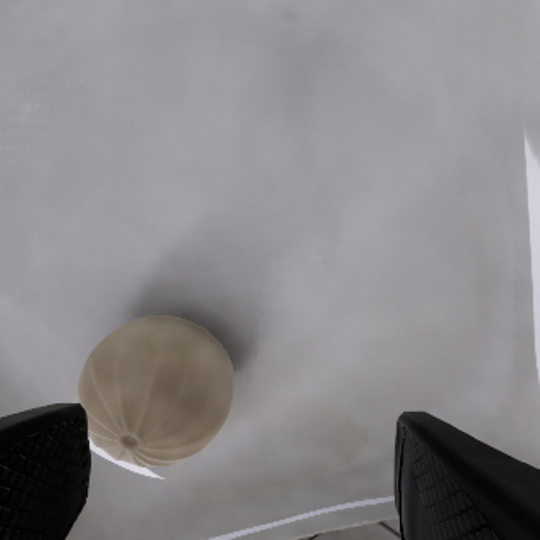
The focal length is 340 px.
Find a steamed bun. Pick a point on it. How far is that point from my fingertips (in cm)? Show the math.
Where the fingertips would meet: at (243, 461), depth ≈ 7.3 cm
Steamed bun: at (154, 363), depth ≈ 10.0 cm
Forward = object depth - fingertip depth = 10.0 - 7.3 = 2.7 cm
Right of the fingertips ≈ -3.0 cm
Down from the fingertips ≈ -1.4 cm
Total distance = √(forward² + right² + down²) = √(2.7² + (-3.0)² + (-1.4)²) = 4.3 cm
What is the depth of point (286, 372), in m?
0.139
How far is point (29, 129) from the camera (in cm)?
10.3
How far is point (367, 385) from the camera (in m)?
0.143
